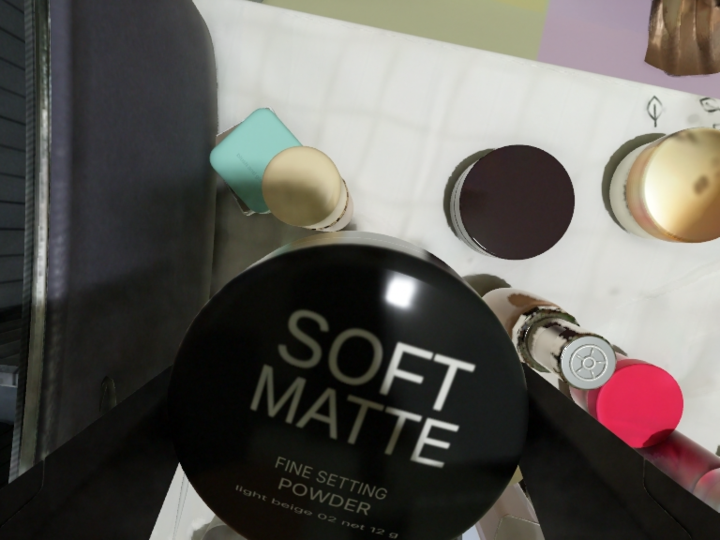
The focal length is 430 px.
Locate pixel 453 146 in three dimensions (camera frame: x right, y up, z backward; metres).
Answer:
(0.066, 0.087, -0.303)

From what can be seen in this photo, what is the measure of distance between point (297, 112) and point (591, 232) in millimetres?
225

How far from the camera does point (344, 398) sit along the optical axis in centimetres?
8.4

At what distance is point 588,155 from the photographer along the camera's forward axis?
0.989ft

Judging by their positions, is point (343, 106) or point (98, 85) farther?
point (343, 106)

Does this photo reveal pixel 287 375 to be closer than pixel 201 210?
Yes

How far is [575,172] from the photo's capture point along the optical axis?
303 millimetres

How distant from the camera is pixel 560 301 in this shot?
1.017 feet

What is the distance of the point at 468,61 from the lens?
0.298 meters

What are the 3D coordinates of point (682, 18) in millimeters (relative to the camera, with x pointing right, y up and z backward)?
(474, 369, -630)

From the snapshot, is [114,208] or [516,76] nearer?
[114,208]

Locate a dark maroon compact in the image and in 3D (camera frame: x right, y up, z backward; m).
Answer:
(503, 217), at (0.092, 0.034, -0.273)

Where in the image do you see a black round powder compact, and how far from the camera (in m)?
[348,413], 0.084 m

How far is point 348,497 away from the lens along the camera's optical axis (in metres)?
0.090

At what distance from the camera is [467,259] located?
30.9cm

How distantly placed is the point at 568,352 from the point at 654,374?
133 millimetres

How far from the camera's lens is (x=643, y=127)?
0.982 ft

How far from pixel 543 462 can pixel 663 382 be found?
0.240 metres

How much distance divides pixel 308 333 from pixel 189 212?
0.203m
